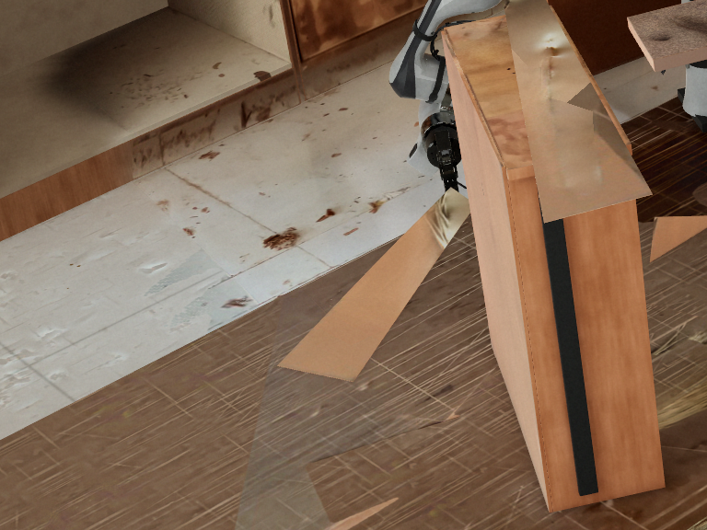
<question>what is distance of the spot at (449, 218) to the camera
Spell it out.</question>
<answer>Four hundred thirty-three centimetres</answer>
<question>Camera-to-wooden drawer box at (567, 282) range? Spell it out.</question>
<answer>Three hundred twenty-seven centimetres</answer>
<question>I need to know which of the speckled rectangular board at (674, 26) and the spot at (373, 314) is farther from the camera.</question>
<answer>The spot at (373, 314)</answer>
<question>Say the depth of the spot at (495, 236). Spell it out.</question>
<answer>Three hundred forty-five centimetres</answer>
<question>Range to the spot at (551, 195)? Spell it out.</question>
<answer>Three hundred eight centimetres</answer>
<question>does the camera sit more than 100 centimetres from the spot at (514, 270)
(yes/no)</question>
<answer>Yes</answer>
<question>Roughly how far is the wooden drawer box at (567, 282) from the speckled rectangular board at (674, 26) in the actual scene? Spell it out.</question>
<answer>Forty centimetres</answer>
